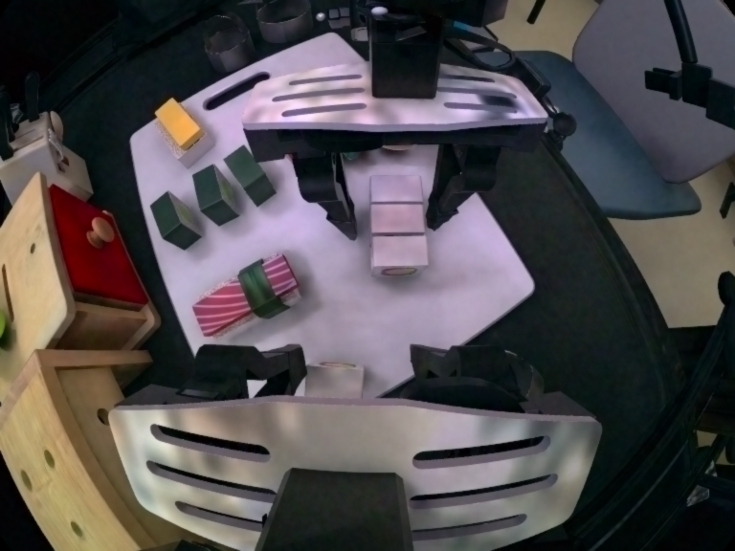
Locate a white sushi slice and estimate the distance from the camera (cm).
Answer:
[403, 254], 20.1 cm

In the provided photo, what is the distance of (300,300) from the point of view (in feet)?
0.755

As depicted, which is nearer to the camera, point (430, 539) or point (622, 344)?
point (430, 539)

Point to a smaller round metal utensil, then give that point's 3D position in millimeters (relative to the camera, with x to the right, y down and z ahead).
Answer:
(234, 61), at (-153, -246, 275)

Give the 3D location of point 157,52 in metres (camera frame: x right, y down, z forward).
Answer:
(-0.314, -0.334, 0.302)

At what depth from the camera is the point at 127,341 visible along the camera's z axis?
217 mm

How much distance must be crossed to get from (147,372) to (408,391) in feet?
0.868

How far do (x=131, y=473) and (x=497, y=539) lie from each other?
120 millimetres

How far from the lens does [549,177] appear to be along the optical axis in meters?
0.266

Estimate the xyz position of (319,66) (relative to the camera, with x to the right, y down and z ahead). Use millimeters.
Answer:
(-52, -224, 277)

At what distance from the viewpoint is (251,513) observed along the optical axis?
66 mm

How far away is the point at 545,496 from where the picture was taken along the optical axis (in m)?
0.065

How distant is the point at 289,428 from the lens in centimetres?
6.5

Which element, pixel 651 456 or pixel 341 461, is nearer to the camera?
pixel 341 461

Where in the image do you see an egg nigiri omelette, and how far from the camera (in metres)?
(190, 130), 0.224 metres

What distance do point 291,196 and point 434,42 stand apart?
0.579 ft

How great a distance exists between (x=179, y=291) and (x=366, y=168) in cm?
19.1

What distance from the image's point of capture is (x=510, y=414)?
0.217 ft

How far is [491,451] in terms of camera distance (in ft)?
0.244
